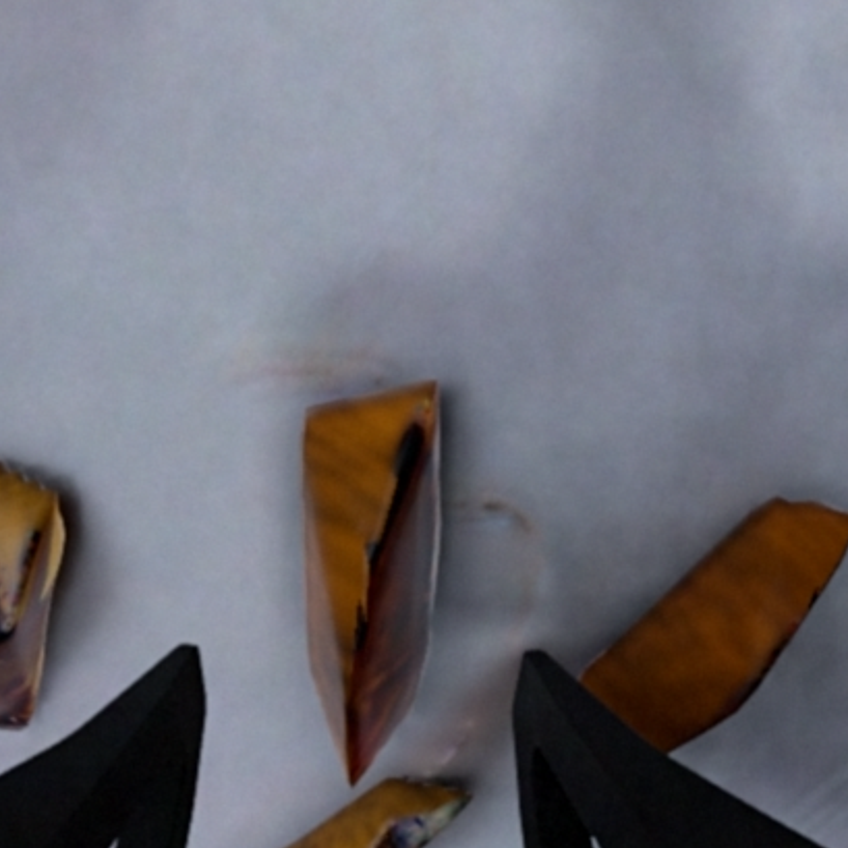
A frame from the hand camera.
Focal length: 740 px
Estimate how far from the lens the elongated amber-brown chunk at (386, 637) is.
It's about 125 millimetres away.

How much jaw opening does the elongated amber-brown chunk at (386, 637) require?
Close to 26 millimetres.

